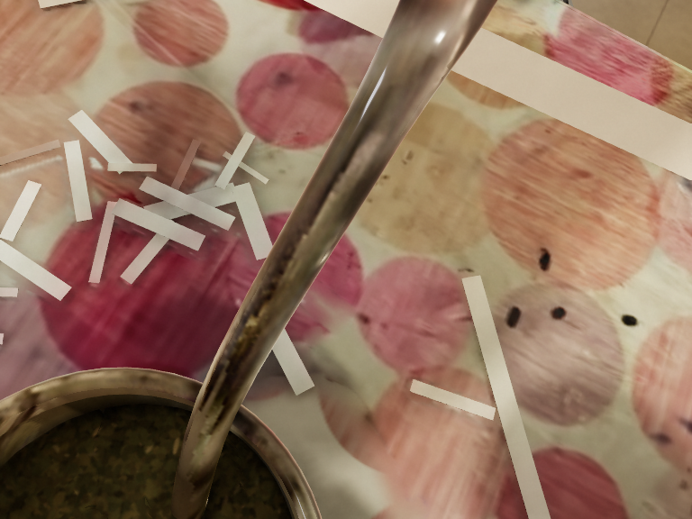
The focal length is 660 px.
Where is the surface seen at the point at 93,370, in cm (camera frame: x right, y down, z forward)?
(-4.7, 2.1, 12.4)

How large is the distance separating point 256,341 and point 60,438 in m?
0.07

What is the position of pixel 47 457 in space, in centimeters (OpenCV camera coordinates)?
(-6.2, 4.1, 13.8)

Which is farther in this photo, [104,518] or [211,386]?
[104,518]

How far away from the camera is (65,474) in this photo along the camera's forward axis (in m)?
0.14

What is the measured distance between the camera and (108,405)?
143 millimetres

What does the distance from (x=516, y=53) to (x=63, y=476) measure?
237 mm

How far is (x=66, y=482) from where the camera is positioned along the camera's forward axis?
13.7cm

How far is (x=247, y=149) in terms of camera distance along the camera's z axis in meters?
0.25

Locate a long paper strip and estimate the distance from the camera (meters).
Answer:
[483,64], 0.279 meters

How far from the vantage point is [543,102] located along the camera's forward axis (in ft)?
0.91

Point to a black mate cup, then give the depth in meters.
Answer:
(128, 383), 0.123 meters

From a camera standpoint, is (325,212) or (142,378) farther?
(142,378)

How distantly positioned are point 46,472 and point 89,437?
11 mm

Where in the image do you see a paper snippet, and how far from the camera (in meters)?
(57, 291), 0.222 meters

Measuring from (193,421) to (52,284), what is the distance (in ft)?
0.43

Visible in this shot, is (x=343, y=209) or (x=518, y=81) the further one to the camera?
(x=518, y=81)

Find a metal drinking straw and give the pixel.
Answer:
(401, 88)

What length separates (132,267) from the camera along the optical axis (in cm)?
22.9

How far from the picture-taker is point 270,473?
0.14 meters

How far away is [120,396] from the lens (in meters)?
0.13
